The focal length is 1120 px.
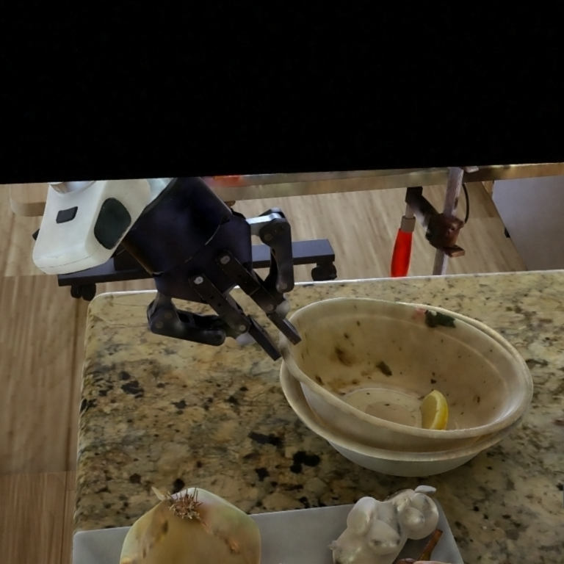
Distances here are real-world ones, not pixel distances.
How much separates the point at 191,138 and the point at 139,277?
93.11 inches

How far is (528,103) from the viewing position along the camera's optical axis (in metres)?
0.325

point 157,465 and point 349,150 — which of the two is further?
point 157,465

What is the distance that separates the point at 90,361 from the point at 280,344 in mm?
222

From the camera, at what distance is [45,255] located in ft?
2.447

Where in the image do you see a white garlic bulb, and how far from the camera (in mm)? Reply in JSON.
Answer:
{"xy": [395, 517], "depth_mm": 798}

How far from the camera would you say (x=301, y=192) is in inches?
52.10

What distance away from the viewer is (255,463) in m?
0.915

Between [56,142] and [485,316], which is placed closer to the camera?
[56,142]

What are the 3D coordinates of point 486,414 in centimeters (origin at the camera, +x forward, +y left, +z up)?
(92.1, -16.8, -10.9)

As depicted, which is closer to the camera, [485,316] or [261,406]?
[261,406]

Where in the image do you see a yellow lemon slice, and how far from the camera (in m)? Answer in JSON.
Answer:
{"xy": [432, 416], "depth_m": 0.920}

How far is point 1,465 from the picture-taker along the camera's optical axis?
2.233 m

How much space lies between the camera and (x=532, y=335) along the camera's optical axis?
1.069 meters

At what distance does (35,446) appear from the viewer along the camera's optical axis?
2280 mm

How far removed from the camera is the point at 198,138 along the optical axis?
0.319m

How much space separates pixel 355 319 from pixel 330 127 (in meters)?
0.667

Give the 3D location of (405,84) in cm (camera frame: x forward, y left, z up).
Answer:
(31.7, -3.5, 5.6)

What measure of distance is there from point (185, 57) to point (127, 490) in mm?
631
